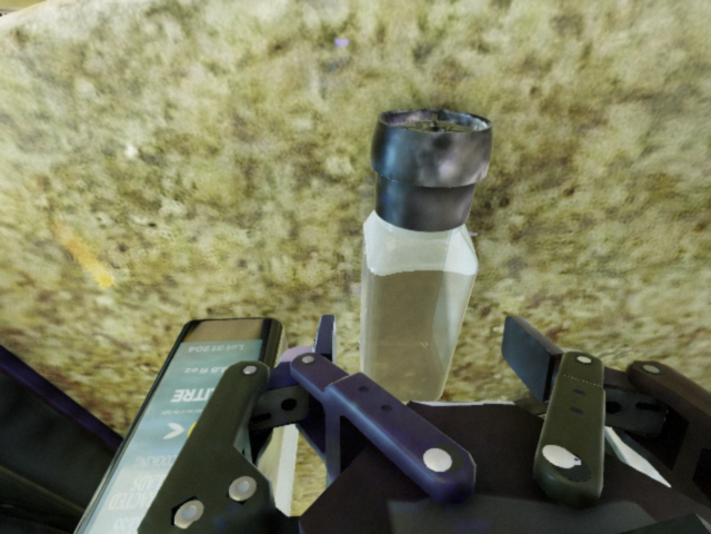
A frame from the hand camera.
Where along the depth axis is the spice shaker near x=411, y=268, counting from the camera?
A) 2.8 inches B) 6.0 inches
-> B) 6.0 inches
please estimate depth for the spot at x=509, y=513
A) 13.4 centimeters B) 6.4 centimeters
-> B) 6.4 centimeters
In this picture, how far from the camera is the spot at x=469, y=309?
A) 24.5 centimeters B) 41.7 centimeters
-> A) 24.5 centimeters
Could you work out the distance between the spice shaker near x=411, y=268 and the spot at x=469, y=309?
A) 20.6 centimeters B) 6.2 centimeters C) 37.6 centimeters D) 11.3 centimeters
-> D) 11.3 centimeters
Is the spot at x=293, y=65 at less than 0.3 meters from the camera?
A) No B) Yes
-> B) Yes
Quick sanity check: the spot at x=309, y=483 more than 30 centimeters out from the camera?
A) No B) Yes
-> B) Yes
